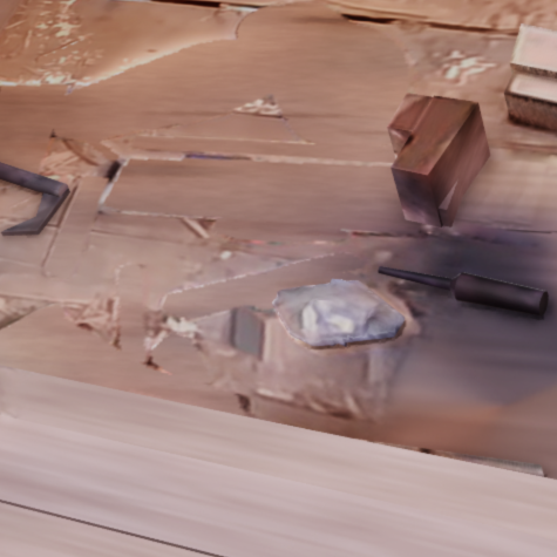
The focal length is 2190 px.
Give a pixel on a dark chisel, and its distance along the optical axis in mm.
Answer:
(527, 298), 2349 mm

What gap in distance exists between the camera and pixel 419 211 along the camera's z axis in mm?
2477

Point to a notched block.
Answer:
[445,148]

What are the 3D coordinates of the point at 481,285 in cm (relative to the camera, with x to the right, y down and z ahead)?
(22.1, 0.8, 237.2)

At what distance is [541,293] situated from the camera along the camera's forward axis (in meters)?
2.347

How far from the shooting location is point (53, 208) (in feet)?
8.663

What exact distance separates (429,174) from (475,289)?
14.4 centimetres

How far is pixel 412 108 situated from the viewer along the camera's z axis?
249.4 cm

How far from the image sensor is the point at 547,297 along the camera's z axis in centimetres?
236.2

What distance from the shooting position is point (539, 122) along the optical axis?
2.541m

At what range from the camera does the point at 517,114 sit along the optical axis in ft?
8.365

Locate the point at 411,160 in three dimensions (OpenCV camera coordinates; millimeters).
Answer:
(148, -132, 2438)

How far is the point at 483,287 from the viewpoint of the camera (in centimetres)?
237.0
